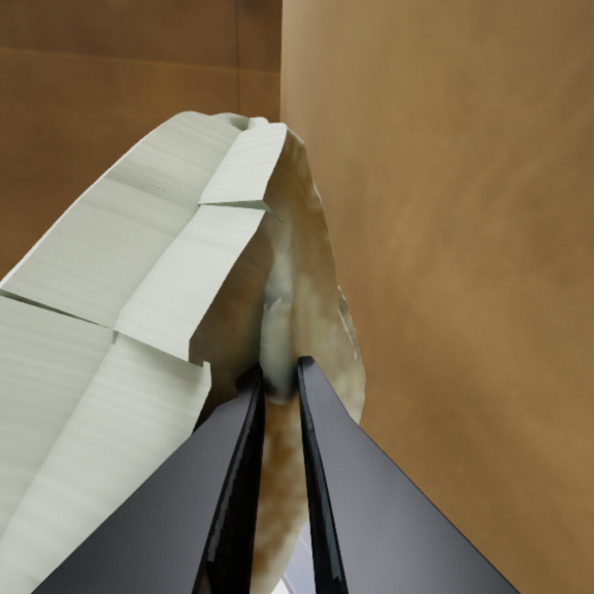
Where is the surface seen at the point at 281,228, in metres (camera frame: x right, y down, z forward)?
(-0.004, -0.019, 0.089)

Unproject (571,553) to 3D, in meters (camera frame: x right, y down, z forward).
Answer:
(0.198, 0.184, 0.241)

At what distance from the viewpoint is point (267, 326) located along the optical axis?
87 millimetres

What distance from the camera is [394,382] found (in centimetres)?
43.5

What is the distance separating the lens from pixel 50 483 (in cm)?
6.6

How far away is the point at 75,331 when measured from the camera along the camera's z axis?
7.9 cm

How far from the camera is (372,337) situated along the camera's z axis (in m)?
0.48

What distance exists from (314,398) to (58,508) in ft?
0.17

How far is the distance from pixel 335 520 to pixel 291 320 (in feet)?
0.17

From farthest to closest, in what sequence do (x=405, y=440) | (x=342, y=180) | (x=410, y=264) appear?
(x=342, y=180), (x=405, y=440), (x=410, y=264)

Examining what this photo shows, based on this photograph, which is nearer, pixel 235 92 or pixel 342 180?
pixel 342 180

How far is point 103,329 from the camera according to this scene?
0.08 meters

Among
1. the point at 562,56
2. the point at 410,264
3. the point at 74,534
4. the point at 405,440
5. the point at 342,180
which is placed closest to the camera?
the point at 74,534

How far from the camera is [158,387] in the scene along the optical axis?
0.07 m

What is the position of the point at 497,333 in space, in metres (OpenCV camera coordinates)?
(0.170, 0.031, 0.278)

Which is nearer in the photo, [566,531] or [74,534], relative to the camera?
[74,534]

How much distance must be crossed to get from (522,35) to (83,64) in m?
0.77

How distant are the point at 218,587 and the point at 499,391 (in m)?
0.31

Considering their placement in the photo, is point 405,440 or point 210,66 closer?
point 405,440

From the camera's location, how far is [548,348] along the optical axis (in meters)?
0.24

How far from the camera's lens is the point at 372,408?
49.8 centimetres

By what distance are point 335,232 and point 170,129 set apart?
18.27 inches
